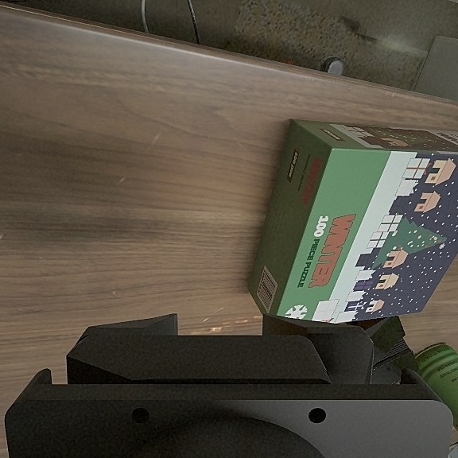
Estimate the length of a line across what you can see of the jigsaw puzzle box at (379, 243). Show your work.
Physical size ≈ 16.2 cm
Endpoints: (372, 318), (391, 126)
Size in the image = sqrt((391 - 372)^2 + (318 - 126)^2) = 193 px
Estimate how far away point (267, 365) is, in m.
0.097
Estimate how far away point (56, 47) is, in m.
0.200
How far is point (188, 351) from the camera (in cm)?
10.5
